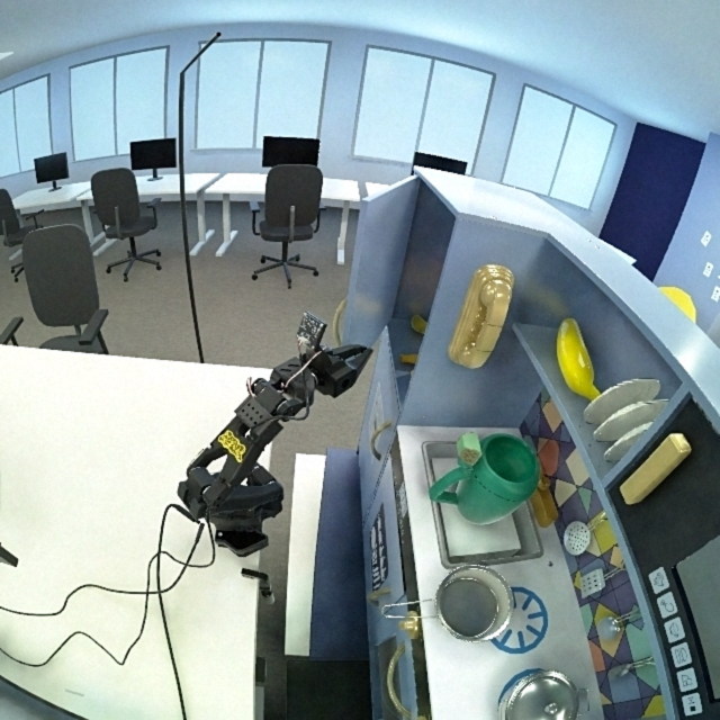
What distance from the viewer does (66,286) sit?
1.480 metres

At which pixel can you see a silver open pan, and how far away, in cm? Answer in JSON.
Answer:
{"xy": [488, 610], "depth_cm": 36.4}

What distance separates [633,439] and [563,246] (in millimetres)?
218

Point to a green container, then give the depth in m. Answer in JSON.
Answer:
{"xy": [470, 506], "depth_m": 0.444}

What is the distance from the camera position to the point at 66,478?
54.3 cm

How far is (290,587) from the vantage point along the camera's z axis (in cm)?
75.4

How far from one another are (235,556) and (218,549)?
0.031m

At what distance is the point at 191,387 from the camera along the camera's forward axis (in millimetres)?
790

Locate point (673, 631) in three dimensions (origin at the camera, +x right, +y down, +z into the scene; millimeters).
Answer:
(229, 198, 145)

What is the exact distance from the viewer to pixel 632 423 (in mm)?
303

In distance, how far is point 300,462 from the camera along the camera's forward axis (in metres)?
1.043

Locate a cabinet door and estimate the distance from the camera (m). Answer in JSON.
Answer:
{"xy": [370, 297], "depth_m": 0.551}

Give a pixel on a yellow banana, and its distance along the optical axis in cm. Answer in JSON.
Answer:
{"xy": [578, 371], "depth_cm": 34.7}

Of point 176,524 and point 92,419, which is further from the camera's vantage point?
point 92,419

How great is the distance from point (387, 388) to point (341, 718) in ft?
2.410

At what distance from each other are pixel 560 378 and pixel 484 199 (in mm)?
256

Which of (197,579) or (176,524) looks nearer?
(197,579)

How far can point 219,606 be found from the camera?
0.448 metres

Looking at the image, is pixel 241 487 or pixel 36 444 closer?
pixel 241 487

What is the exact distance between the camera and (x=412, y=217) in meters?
0.628

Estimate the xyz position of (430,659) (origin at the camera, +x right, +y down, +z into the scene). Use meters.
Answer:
(0.079, 0.338, 0.314)
